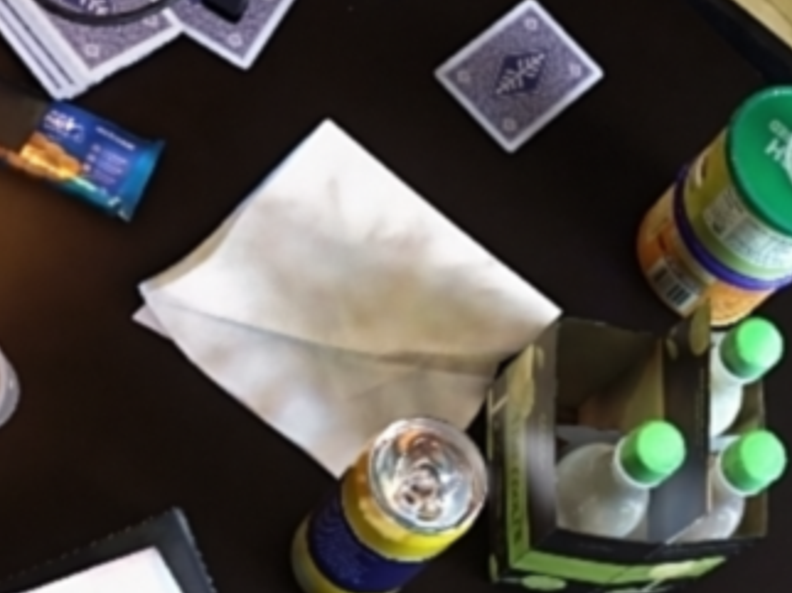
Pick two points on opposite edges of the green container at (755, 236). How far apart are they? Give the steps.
True span ~ 8.0 cm
Endpoints: (691, 167), (791, 274)
Span in pixels = sqrt((791 - 691)**2 + (274 - 167)**2) = 146 px
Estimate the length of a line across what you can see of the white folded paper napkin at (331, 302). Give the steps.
True span ~ 16.5 cm
Endpoints: (228, 217), (473, 418)
Span in pixels = sqrt((473 - 228)**2 + (418 - 217)**2) = 317 px
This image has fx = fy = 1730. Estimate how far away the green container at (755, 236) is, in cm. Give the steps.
Depth = focal length * true span / span in pixels = 1730 * 8.0 / 146 = 94.8 cm
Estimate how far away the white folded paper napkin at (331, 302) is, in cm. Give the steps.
Depth = focal length * true span / span in pixels = 1730 * 16.5 / 317 = 90.0 cm
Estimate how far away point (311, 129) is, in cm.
94.5
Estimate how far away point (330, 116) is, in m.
0.95
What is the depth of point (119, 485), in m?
0.84
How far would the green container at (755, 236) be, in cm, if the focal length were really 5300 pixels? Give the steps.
Depth = focal length * true span / span in pixels = 5300 * 8.0 / 146 = 290.4 cm
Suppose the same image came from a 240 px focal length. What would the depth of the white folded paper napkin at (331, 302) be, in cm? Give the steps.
Depth = focal length * true span / span in pixels = 240 * 16.5 / 317 = 12.5 cm
